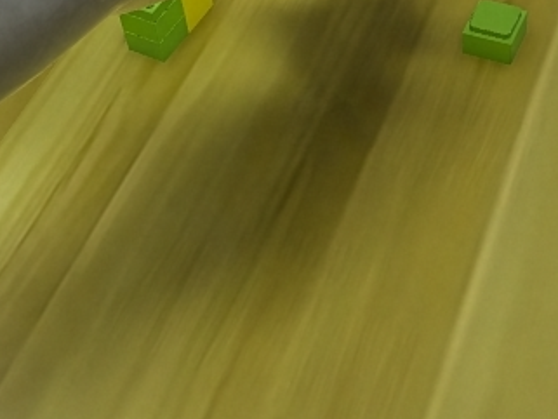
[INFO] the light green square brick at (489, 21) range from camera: 707 mm
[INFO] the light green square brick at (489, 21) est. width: 37 mm
